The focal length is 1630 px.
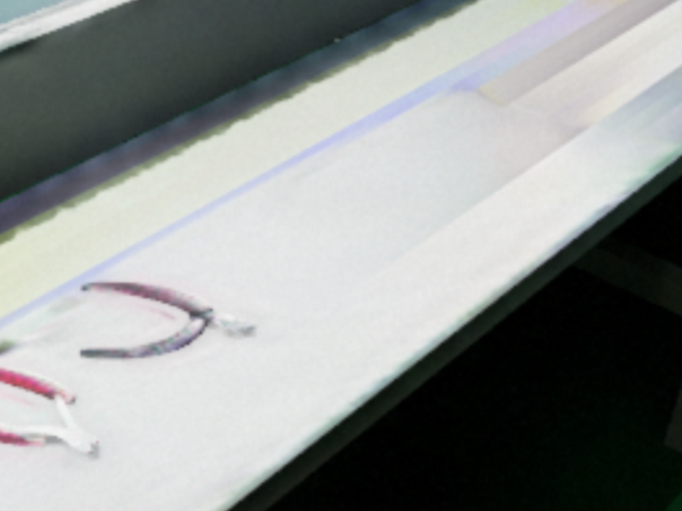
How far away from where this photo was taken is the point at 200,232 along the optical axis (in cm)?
112.6

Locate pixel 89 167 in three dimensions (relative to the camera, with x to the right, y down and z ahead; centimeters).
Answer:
(-17.9, -6.3, 118.0)

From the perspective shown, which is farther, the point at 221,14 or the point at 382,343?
the point at 221,14

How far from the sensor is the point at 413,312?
1077 mm

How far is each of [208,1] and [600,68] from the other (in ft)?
1.28

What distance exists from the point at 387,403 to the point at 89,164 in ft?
1.02

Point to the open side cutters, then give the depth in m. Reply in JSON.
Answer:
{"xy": [182, 299], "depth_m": 1.045}

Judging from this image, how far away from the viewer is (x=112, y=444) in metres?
0.92

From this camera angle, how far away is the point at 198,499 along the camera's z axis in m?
0.89

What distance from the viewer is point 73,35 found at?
43.81 inches

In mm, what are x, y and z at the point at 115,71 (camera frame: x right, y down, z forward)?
(-159, -130, 1171)

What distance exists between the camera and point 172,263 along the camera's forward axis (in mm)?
1089

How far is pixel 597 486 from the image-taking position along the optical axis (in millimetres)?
2001

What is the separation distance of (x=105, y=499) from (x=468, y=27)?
2.375 ft

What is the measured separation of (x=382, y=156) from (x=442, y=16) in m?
0.28

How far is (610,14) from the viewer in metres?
1.55
